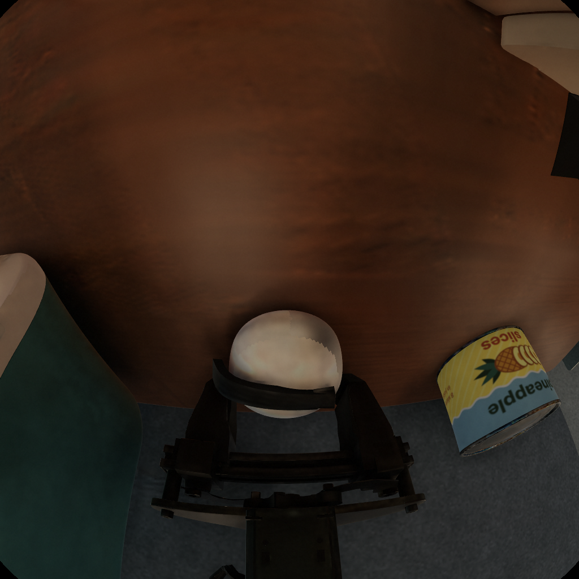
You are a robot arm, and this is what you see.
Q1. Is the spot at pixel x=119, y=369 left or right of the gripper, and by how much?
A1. Left 10.0 cm

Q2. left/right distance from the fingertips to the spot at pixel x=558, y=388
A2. Right 30.5 cm

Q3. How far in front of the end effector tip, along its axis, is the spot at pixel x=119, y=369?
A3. Approx. 0.8 cm

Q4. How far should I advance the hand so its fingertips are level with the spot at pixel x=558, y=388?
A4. Approx. 1.6 cm

